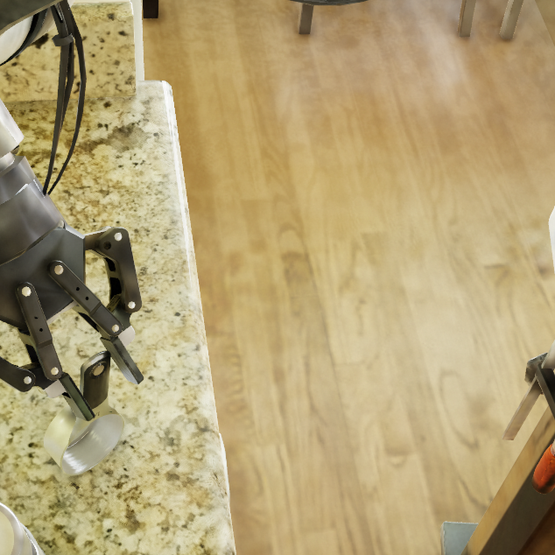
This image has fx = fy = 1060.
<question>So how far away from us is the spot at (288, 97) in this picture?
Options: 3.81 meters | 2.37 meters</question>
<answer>2.37 meters</answer>
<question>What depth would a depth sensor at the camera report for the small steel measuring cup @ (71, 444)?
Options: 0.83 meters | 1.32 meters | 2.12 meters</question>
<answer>0.83 meters</answer>
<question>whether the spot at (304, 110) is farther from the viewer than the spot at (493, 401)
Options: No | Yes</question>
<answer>Yes</answer>
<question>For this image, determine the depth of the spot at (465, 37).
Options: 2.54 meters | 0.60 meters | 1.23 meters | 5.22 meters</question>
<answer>2.54 meters</answer>
